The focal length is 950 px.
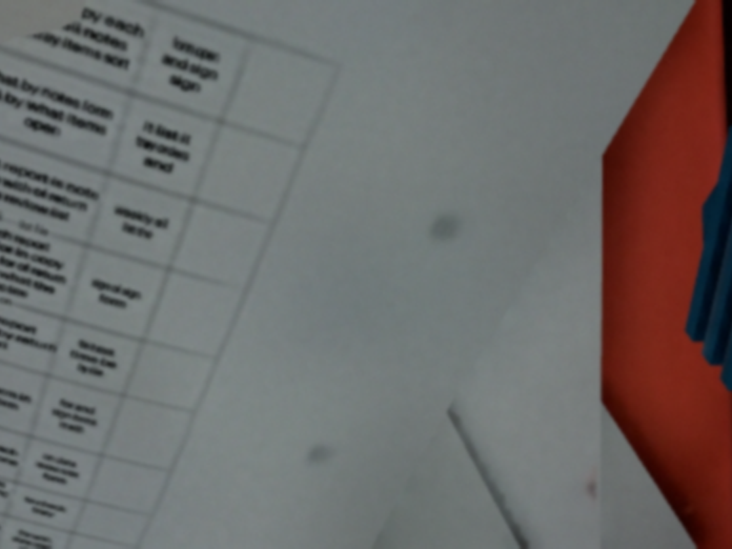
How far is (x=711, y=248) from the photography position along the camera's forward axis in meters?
0.085

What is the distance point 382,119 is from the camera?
157 millimetres

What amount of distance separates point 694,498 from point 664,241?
0.281ft

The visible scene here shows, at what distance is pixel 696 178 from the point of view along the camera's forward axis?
0.185 metres

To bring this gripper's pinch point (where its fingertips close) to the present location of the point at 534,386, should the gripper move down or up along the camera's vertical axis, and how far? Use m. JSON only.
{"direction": "down", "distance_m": 0.028}

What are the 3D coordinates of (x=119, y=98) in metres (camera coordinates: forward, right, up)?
(0.152, -0.040, 0.028)

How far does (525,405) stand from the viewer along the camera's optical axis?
0.206m

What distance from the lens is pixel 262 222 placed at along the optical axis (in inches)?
6.59

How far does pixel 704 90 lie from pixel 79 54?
10.9 centimetres

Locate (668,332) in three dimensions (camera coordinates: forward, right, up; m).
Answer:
(0.210, 0.066, -0.013)

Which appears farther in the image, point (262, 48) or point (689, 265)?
point (689, 265)

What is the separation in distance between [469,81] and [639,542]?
0.139 metres

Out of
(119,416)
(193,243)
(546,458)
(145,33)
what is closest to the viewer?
(145,33)

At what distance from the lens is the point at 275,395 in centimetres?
19.2

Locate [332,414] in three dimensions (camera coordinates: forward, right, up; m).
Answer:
(0.197, -0.007, -0.029)

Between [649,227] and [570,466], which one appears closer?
[649,227]

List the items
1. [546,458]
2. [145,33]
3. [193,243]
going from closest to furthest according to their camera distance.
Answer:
1. [145,33]
2. [193,243]
3. [546,458]

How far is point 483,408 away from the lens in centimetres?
20.6

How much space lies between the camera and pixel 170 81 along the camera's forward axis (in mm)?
151

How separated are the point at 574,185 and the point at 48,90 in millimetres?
90

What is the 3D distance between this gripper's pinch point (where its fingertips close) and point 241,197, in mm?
82

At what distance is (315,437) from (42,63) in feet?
0.308

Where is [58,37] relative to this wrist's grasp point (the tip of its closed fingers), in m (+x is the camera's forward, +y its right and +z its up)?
(0.062, -0.041, 0.032)

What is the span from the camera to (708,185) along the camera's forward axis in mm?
187

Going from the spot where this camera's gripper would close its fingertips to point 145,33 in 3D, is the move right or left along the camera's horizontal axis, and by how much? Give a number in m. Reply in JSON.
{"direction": "left", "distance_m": 0.027}

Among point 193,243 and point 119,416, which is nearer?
point 193,243

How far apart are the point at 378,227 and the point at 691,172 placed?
0.063m
